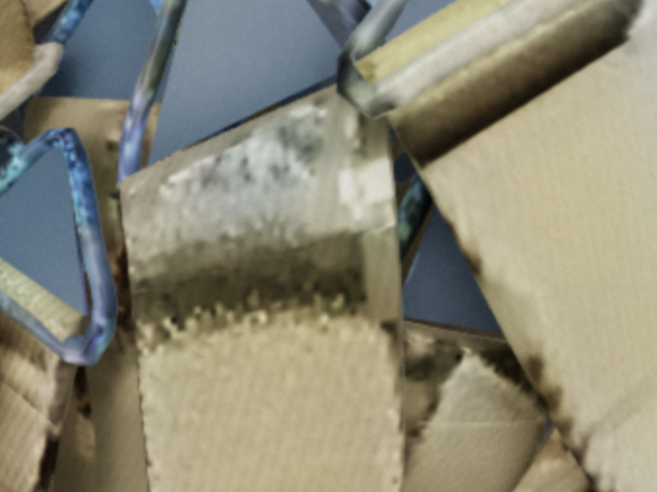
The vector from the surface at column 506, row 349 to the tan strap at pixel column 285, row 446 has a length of 3.6 centimetres.
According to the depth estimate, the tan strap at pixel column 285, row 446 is 8.1 centimetres from the camera.
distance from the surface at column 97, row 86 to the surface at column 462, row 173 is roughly 6.4 centimetres
